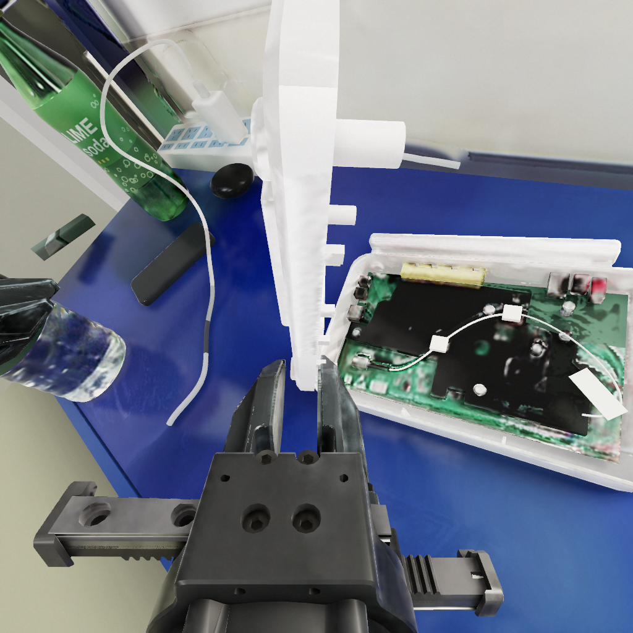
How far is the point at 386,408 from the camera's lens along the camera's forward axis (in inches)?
9.16

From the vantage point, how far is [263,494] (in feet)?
0.236

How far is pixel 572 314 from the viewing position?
20.6cm

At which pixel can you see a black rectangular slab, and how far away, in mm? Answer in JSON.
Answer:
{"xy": [191, 245], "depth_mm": 398}

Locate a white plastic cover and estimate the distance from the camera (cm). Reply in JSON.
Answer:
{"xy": [283, 118], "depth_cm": 4.6}

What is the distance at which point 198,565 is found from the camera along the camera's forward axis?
0.198 ft

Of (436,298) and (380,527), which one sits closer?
(380,527)

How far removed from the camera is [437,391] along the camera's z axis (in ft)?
0.695

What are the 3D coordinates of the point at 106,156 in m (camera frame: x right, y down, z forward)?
(-0.229, -0.175, 0.375)

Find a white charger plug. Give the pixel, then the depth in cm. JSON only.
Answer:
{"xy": [213, 106], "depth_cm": 37.3}

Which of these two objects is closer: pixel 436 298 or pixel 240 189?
pixel 436 298

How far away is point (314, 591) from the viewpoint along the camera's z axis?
0.061 meters

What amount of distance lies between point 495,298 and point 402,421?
10.0cm

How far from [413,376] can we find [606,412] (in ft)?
0.325

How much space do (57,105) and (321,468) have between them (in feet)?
1.382

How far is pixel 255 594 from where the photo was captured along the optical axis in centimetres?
6.0

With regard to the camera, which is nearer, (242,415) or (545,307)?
(242,415)

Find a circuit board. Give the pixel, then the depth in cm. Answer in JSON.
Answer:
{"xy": [566, 339], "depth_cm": 19.3}

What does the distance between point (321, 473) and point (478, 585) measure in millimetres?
59

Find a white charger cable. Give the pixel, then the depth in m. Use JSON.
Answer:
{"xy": [125, 154], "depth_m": 0.344}

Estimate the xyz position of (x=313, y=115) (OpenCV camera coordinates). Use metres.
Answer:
(0.000, -0.027, 0.045)

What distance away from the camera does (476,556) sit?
3.86 inches
